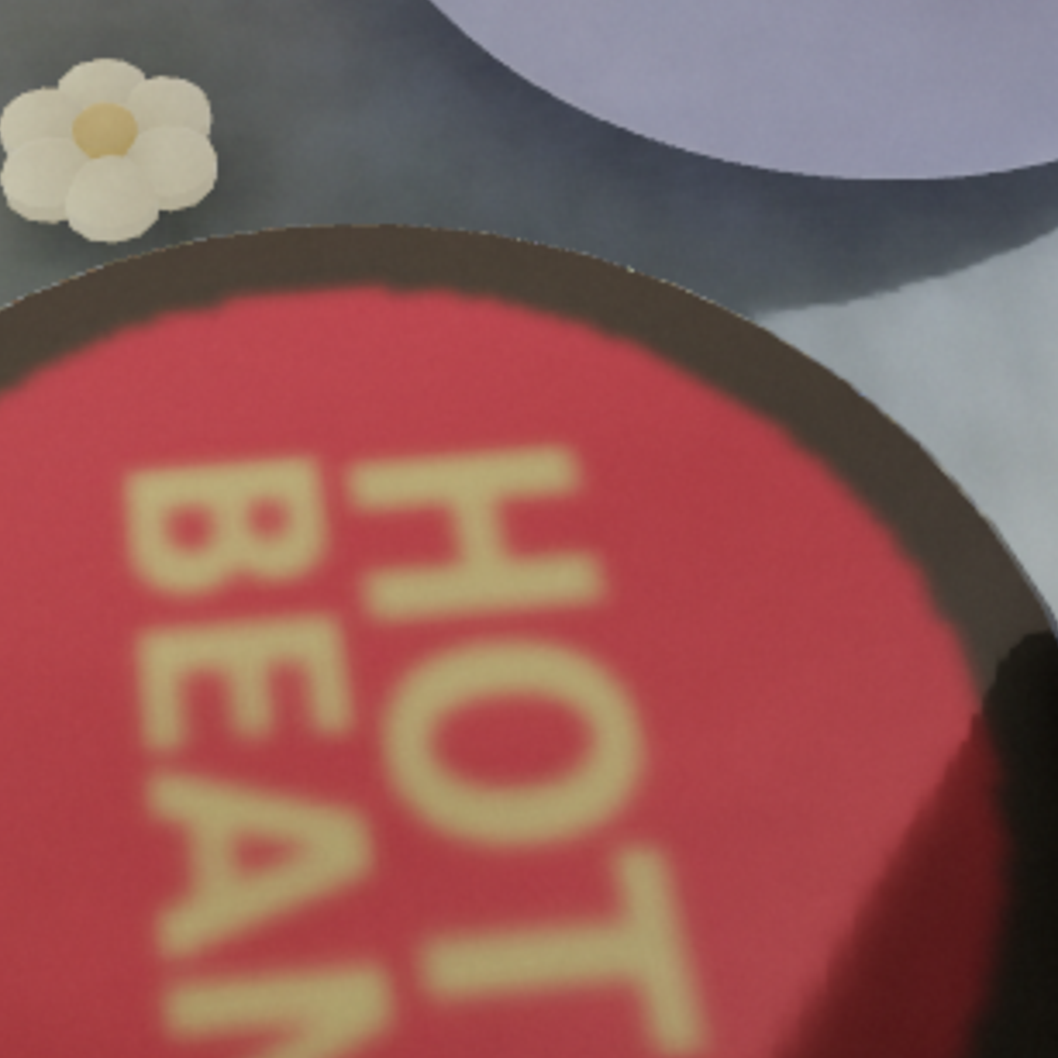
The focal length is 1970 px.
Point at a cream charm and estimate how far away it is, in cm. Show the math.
Pixel: (163, 156)
Edges: (3, 149), (213, 149)
Span in pixels = 213 - 3 = 210 px
Real span ≈ 1.9 cm
Distance = focal length * real span / span in pixels = 1970 * 1.9 / 210 = 17.8 cm
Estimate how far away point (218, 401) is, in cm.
10.6
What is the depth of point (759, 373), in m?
0.107
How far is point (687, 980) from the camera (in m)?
0.088
